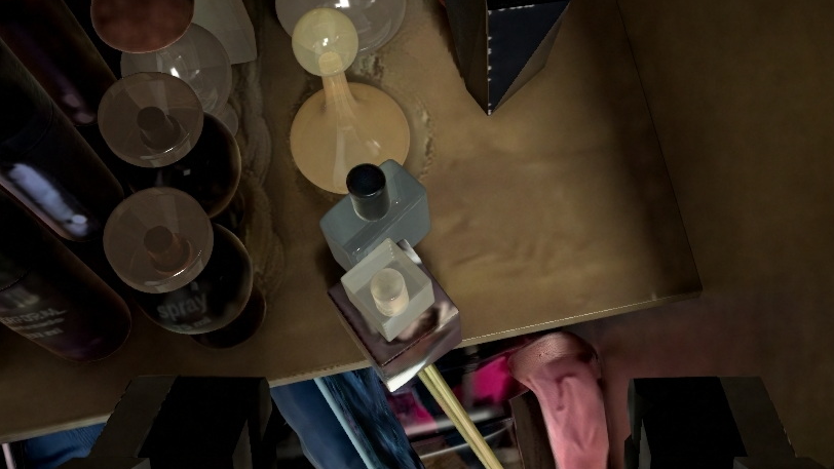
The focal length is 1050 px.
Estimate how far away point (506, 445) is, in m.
1.13
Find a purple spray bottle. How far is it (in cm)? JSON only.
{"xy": [76, 309], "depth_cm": 54.7}
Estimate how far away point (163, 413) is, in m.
0.11
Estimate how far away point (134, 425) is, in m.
0.11
